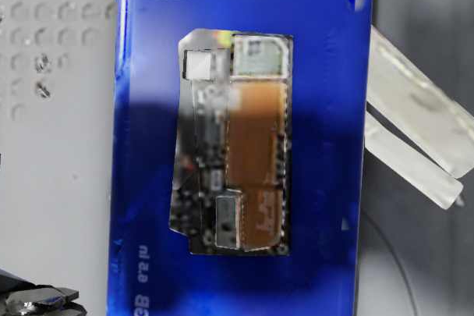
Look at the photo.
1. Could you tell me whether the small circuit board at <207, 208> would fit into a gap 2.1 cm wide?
no
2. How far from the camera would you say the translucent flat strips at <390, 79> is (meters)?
around 0.19 m
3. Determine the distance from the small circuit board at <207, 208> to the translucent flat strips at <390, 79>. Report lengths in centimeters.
around 7 cm
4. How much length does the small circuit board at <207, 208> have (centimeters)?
around 7 cm
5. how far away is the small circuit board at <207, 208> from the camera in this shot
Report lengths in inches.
around 7 in
